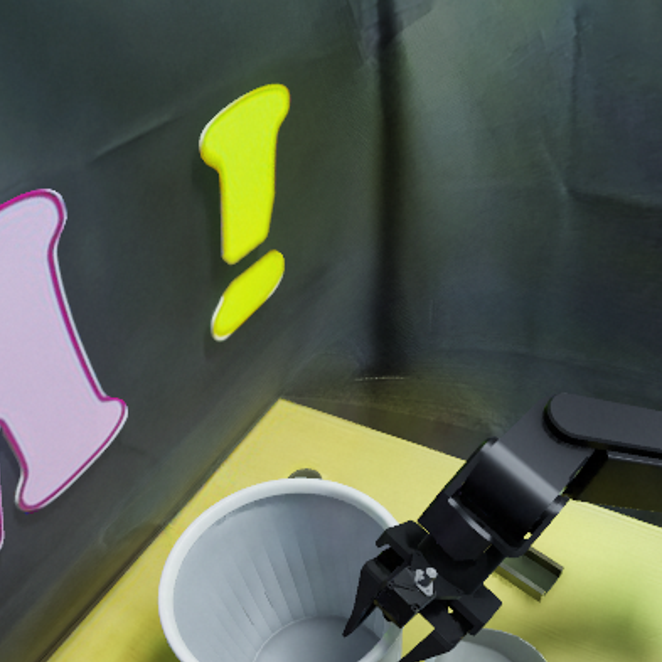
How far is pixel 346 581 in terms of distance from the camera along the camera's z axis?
0.704 meters

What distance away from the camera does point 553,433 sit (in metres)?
0.435

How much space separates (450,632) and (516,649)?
1.081ft

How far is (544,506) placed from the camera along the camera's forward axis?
15.63 inches

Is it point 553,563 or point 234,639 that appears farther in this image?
point 553,563

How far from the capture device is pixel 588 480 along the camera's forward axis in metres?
0.450

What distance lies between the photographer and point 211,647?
0.605 meters

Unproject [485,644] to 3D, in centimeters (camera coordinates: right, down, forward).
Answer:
(19.7, 37.4, 68.9)

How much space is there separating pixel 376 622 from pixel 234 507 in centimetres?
25.3

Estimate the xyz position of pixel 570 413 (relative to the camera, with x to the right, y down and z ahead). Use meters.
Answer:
(0.176, 0.057, 0.440)

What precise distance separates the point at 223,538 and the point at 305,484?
0.107 m

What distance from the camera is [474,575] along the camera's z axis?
0.417 metres

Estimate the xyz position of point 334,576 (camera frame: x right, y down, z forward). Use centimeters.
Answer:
(0.7, 28.9, 70.6)

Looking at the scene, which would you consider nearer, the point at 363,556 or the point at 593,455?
the point at 593,455

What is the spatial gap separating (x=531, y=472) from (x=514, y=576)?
1.349ft

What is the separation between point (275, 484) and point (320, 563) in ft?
0.471

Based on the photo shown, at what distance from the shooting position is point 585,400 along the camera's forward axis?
0.452m

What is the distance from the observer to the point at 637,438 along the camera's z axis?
43.2cm

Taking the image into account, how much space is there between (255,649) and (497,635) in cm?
30.1

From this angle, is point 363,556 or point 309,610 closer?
point 363,556

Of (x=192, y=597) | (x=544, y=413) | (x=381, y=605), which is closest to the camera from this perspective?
(x=381, y=605)

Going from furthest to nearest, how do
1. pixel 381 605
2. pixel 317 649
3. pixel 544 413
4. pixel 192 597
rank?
1. pixel 317 649
2. pixel 192 597
3. pixel 544 413
4. pixel 381 605

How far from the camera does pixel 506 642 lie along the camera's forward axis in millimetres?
668
